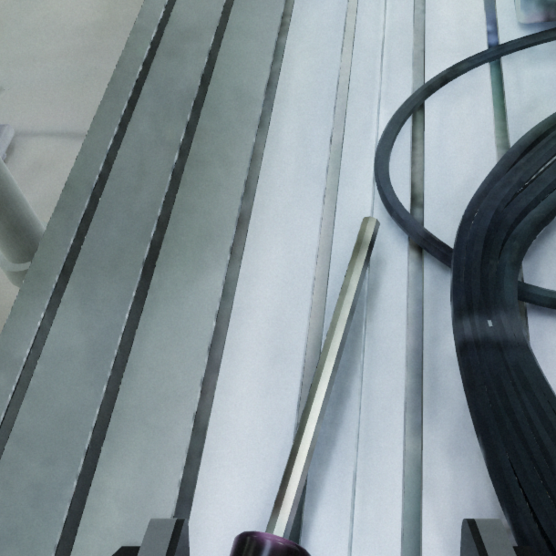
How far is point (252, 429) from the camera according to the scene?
8.72 inches

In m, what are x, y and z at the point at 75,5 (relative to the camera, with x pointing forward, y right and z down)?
(1.884, -0.495, -0.667)

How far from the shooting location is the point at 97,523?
0.213 meters

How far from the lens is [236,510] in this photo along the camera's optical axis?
0.208 m

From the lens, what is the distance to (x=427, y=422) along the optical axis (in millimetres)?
212

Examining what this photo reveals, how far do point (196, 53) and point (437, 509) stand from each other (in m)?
0.227

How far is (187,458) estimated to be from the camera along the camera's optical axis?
22.1 centimetres

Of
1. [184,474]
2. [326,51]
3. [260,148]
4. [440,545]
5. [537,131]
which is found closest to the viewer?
[440,545]

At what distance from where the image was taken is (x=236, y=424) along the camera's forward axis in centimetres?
22.3

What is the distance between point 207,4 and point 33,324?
0.609 feet

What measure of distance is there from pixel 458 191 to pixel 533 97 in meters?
0.055

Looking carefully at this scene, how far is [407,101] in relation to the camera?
0.290 meters

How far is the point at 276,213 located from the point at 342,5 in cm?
12.8

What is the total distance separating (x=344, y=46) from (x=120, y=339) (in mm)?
161

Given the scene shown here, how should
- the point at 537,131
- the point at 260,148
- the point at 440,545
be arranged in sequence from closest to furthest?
1. the point at 440,545
2. the point at 537,131
3. the point at 260,148

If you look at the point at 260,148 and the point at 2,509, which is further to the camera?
the point at 260,148

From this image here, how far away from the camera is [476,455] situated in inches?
8.03

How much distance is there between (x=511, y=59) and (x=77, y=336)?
0.193 meters

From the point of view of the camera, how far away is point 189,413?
22.9cm

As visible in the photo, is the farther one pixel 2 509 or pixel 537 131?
pixel 537 131

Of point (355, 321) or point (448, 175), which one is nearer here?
point (355, 321)

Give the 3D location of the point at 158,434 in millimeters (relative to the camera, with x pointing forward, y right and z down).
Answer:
(226, -34, 44)

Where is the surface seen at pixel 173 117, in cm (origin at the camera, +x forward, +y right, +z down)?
(31.6, -4.3, -6.6)
